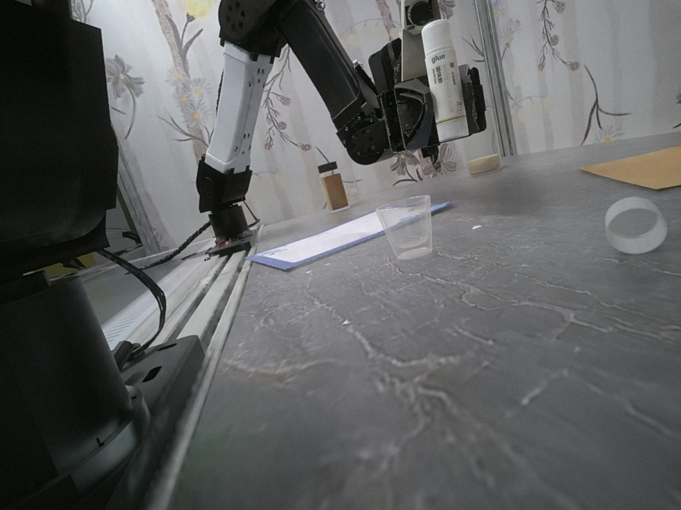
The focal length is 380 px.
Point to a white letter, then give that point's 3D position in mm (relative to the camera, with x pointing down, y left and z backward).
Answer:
[280, 258], at (4, 72, -457)

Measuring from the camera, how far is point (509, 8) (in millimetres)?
962

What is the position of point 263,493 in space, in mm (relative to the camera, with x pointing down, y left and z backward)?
(71, 23, -113)

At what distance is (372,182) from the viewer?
3.525 feet

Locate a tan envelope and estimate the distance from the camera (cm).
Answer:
(653,176), 35.0 cm

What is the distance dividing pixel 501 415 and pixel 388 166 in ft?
3.308

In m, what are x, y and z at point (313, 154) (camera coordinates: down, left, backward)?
(-0.275, 0.074, -1.039)

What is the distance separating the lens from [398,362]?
16.2 centimetres

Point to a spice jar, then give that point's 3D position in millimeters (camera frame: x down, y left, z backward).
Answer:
(328, 180), at (-163, 27, -830)

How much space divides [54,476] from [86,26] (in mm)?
127

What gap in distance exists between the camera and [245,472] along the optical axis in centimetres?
12.3

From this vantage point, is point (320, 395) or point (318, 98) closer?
point (320, 395)

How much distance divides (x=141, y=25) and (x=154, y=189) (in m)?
0.394

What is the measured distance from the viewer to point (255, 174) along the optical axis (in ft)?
3.353

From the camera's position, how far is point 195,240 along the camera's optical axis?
1.020 meters

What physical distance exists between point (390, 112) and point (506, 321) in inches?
11.47

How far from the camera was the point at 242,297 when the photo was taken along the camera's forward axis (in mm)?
339

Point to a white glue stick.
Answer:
[440, 58]

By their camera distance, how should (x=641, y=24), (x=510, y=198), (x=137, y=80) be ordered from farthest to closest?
(x=137, y=80)
(x=641, y=24)
(x=510, y=198)

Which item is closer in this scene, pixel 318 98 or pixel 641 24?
pixel 641 24

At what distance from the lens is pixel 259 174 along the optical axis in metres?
1.024

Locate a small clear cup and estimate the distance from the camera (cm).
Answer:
(398, 223), 29.8 cm
